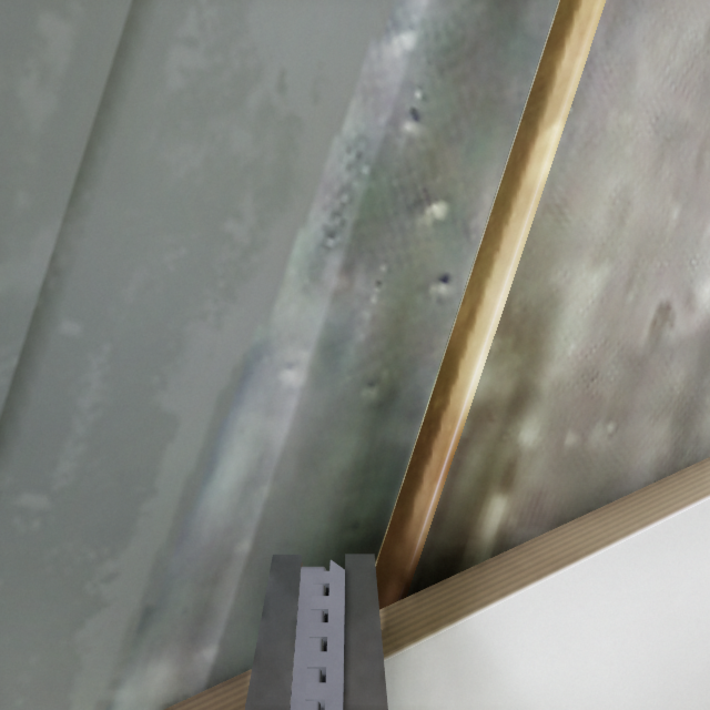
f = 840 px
please estimate depth for point column 305, row 263
I need it in centimetres. Number only.
Answer:
11.5
What's the length of the vector from point column 168, row 421 to point column 631, row 707 (centimetres)? Number only.
Answer:
8.2
closest to cam between point column 168, row 421 and point column 565, row 204?
Answer:
point column 168, row 421
When you look at this picture and think about how far things are from the camera, which would you say is nearer, point column 599, row 544 or point column 407, row 668?
Answer:
point column 407, row 668
Estimate the camera's range to point column 631, row 707. I need it in centimetres. Number only.
Answer:
12.7
How far apart are point column 305, row 263 and point column 419, row 37 in real space, point to point (centimetres)? Number only.
Answer:
3.5
If you measured straight from point column 565, row 204 to point column 599, row 544 with a ruler, what would you get (centimetres)? Number only.
Answer:
5.5
Find the distance between point column 419, row 37 and the camera. I need it in centimetres. Number only.
Answer:
11.7
